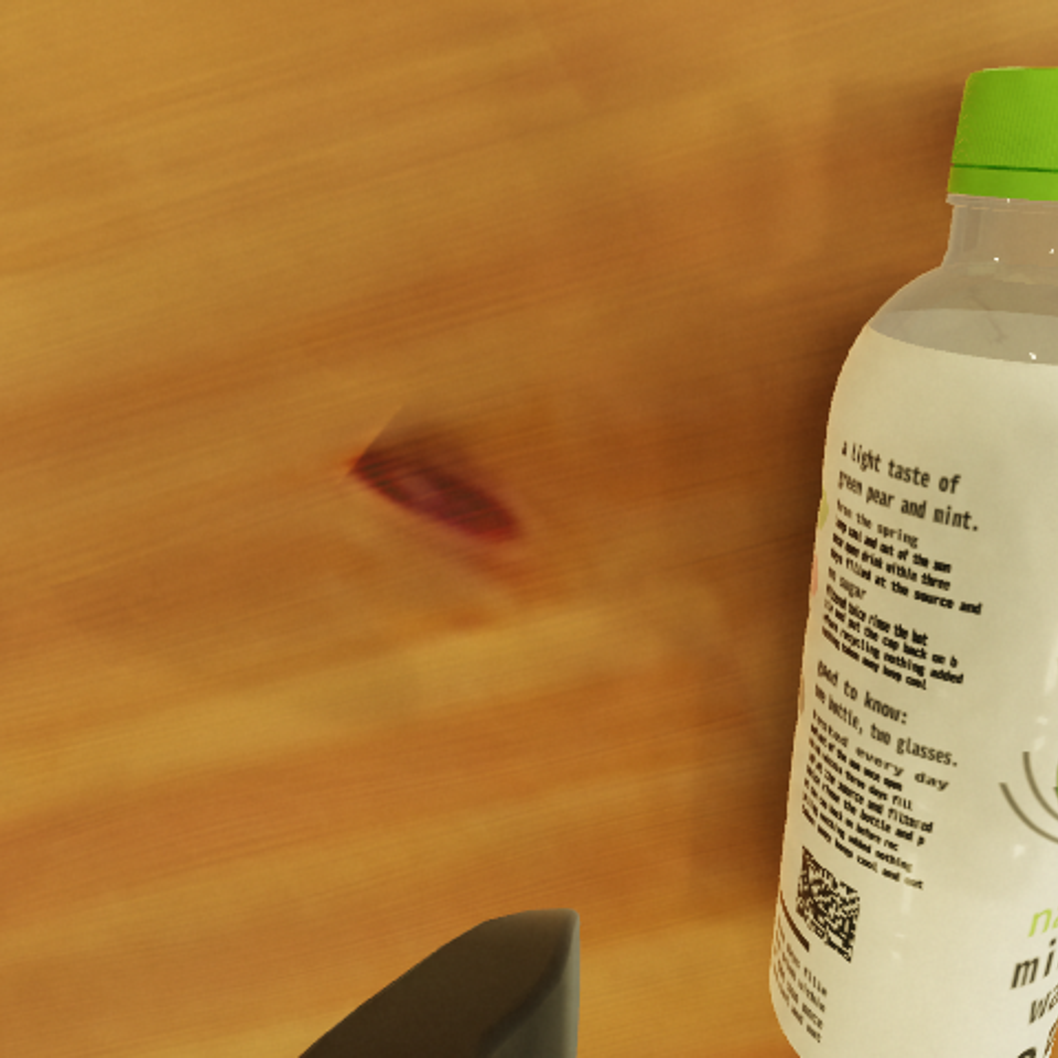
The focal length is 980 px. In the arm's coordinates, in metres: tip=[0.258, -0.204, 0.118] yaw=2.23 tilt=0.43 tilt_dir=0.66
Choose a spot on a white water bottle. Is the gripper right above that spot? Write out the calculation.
White water bottle: at (915, 721)
Spot straight below the gripper: (801, 764)
Offset right in the picture ≈ 0.013 m
Offset up in the picture ≈ 0.024 m
Picture right, in the arm's axes = (cos(yaw), sin(yaw)) = (cos(2.23), sin(2.23)) = (-0.612, 0.790)
Picture up, in the arm's axes = (-sin(yaw), cos(yaw)) = (-0.790, -0.612)
Move = offset right · picture right + offset up · picture up = 0.013 · (-0.612, 0.790) + 0.024 · (-0.790, -0.612) = (-0.027, -0.004) m
Target = tip + move = (0.258, -0.204) + (-0.027, -0.004) = (0.231, -0.208) m
Length of the move = √((-0.027)² + (-0.004)²) = 0.027 m
Lined up (within 0.02 m)? 0.027 ≥ 0.02, so no
